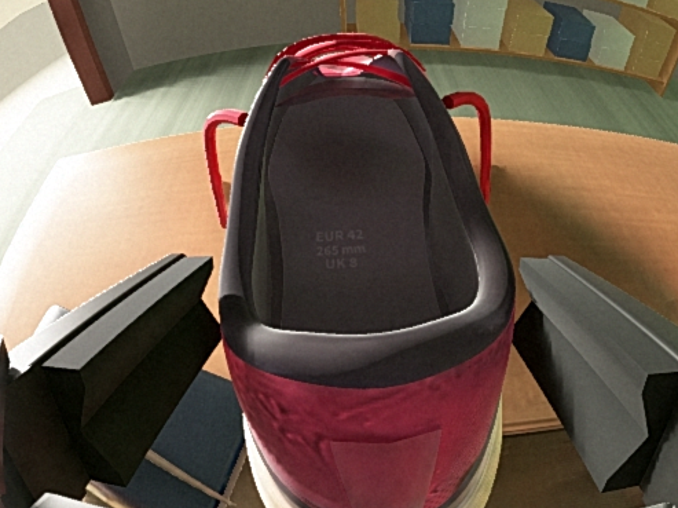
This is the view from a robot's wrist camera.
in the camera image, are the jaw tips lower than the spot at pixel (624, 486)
no

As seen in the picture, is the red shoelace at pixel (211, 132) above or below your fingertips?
above

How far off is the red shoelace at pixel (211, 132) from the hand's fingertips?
9.2 cm

